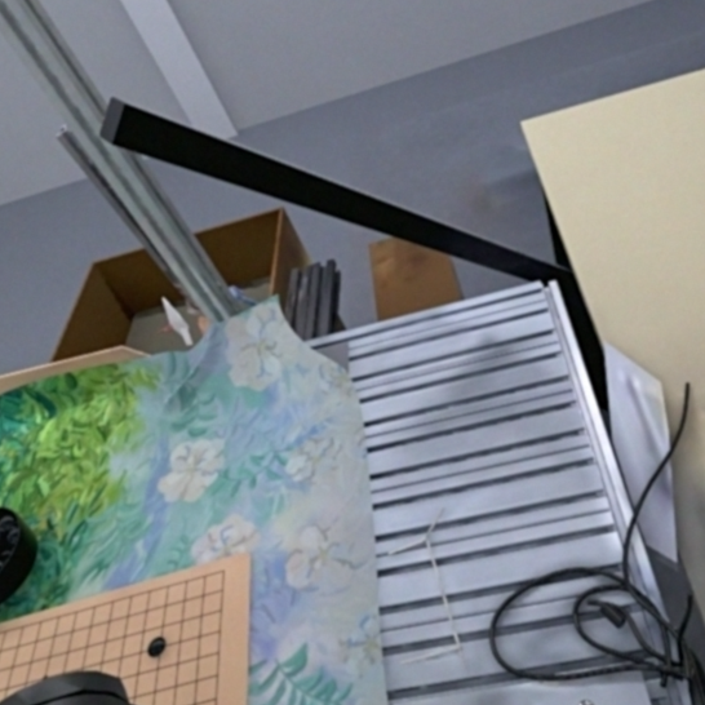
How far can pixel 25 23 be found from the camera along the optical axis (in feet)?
2.396

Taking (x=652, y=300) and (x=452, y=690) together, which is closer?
(x=452, y=690)

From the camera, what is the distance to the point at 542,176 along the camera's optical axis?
1177mm

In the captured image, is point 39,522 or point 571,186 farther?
point 571,186

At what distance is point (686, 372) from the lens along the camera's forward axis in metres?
0.824

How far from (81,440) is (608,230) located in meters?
0.863

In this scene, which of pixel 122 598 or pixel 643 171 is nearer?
pixel 122 598

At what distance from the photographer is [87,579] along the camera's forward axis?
87.1 centimetres

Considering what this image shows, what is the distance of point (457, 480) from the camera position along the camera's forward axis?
775mm

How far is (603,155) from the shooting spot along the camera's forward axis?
115.7cm

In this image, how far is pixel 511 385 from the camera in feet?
2.735

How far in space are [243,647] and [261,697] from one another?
0.185ft

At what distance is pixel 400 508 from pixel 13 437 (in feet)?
2.182

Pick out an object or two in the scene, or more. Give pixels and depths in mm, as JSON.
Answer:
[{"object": "white sheet", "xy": [646, 398], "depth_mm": 796}]

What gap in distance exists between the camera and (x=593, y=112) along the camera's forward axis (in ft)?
4.107

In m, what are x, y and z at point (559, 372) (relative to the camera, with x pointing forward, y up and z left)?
(0.821, -0.024, -0.257)

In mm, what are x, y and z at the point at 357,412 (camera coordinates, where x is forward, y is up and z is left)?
(891, -77, -8)

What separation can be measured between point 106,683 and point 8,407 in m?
0.912
